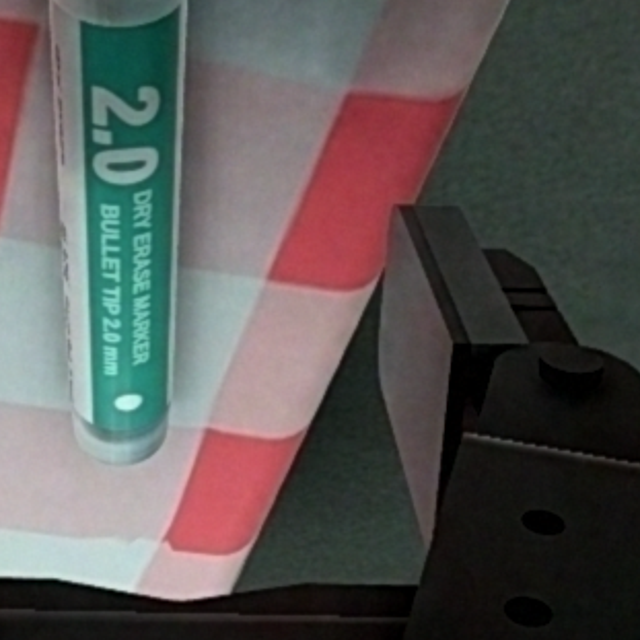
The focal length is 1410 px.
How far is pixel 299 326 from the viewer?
0.745ft

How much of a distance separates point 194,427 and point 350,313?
1.51 inches

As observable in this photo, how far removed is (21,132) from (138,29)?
0.038 metres

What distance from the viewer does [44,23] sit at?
0.580 ft

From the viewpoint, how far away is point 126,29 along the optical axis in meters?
0.159

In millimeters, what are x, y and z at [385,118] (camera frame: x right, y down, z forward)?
(9, -28, 193)

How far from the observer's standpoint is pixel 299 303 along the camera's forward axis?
22.3cm

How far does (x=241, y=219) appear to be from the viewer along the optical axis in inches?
8.14

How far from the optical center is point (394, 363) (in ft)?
0.496

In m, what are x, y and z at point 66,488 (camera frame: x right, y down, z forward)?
(-0.047, 0.031, 0.260)

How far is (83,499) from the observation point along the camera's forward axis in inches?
10.35

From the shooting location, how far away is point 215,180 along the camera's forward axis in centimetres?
20.0

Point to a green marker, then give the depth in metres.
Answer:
(130,52), 0.162 metres
